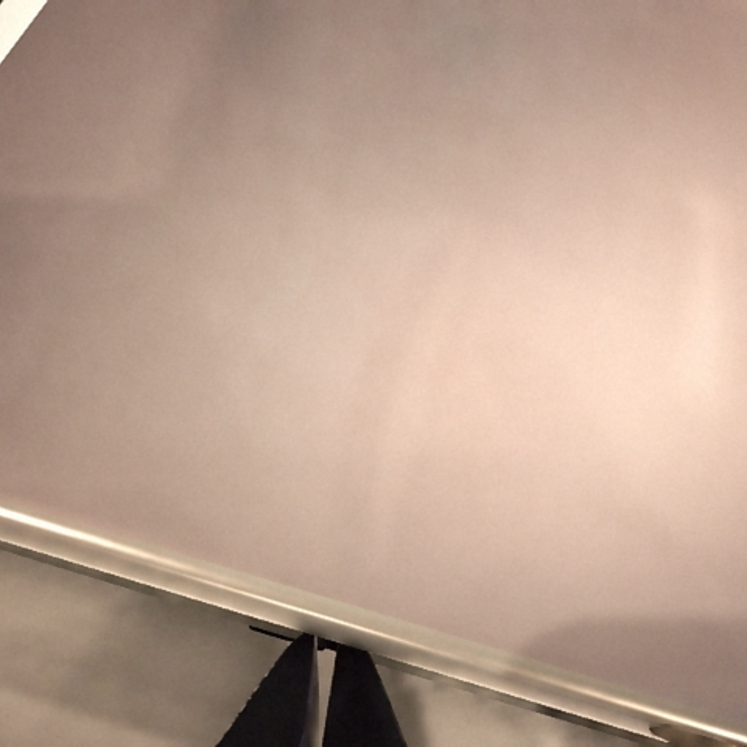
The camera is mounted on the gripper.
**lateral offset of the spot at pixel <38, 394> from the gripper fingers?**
3 cm left

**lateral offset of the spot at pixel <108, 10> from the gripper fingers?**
3 cm left

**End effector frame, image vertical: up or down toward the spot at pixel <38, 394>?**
up

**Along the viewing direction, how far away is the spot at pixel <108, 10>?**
13 cm

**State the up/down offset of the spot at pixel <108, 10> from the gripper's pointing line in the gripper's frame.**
7 cm up

